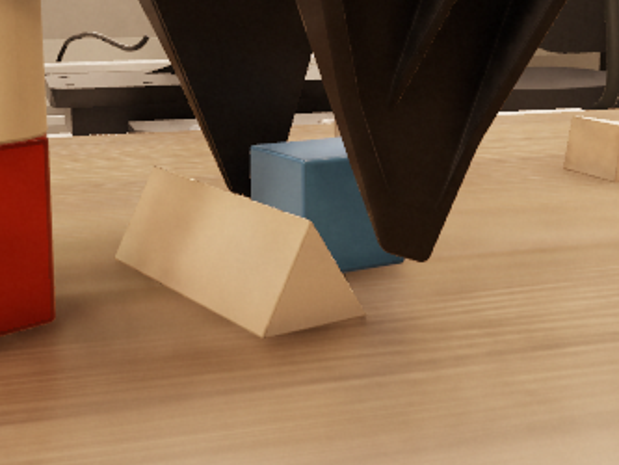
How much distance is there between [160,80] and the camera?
1.965ft

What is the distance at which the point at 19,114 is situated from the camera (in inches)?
9.08

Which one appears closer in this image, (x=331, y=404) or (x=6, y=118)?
(x=331, y=404)

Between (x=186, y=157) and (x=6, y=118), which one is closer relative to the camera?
(x=6, y=118)

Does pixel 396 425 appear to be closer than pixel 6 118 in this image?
Yes

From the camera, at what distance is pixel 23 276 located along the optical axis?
24.1 cm

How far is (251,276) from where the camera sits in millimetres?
247

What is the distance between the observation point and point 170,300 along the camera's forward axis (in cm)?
26.4

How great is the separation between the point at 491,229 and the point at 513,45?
0.320ft

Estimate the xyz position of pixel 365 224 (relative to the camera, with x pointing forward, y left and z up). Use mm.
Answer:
(281, -14, 2)

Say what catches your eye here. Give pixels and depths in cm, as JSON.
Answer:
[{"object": "plain wooden triangular prism", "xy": [214, 270], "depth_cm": 25.9}]

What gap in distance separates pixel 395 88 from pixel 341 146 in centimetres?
5.9

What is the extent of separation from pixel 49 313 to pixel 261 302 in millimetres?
46

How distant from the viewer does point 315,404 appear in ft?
0.67

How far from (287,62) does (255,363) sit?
0.374 feet

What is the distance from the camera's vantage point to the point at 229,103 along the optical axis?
30.5 cm

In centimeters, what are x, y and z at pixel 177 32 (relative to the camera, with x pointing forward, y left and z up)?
(29.5, 3.4, 5.2)

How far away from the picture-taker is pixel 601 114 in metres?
0.55
